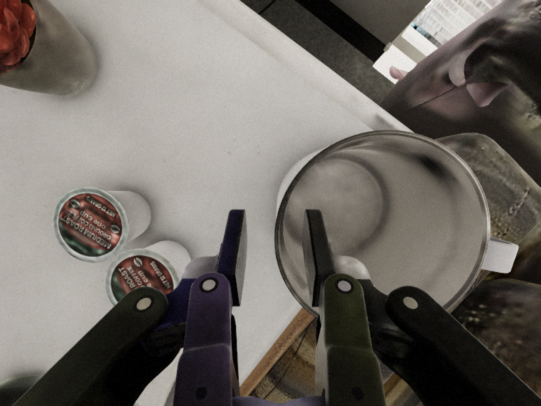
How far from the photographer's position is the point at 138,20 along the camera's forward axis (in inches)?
7.62

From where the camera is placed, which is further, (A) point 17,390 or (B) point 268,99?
(A) point 17,390

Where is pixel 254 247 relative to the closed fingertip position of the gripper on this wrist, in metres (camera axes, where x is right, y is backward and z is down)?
(-0.015, -0.088, 0.025)

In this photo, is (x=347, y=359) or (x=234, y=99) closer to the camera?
(x=347, y=359)

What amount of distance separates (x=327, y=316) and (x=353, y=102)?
0.198 m

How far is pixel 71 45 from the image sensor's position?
16.6cm

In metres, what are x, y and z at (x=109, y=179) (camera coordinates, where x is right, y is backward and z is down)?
(-0.128, -0.210, -0.019)

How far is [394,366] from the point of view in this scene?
0.084 meters

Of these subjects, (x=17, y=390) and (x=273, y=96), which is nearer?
(x=273, y=96)

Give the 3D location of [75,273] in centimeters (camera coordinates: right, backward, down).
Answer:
(-16.3, -22.1, 5.9)

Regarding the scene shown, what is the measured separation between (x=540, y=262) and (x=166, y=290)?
14.50 inches

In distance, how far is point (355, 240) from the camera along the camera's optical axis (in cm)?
20.5

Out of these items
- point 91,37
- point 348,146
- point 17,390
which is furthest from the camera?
point 17,390

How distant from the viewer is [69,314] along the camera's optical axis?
0.741 feet

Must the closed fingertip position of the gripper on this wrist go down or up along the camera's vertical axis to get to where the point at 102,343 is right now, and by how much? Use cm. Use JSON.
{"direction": "down", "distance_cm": 2.6}

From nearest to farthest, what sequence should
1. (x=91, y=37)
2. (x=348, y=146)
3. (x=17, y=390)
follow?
(x=348, y=146) → (x=91, y=37) → (x=17, y=390)

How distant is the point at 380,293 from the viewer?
8.6cm

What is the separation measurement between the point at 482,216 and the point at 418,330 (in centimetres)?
6.7

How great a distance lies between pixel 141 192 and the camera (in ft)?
0.691

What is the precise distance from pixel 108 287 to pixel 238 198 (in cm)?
10.7

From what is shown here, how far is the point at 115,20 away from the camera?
0.637 ft

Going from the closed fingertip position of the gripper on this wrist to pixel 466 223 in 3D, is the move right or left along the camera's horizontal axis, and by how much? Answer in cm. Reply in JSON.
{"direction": "right", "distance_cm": 8.6}

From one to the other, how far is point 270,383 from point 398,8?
2.512ft

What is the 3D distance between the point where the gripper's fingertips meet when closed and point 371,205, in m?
0.107

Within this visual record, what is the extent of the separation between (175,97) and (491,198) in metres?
0.296

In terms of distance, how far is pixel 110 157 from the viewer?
207mm

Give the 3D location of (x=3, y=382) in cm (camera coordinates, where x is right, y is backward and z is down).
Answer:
(-23.1, -22.8, 15.5)
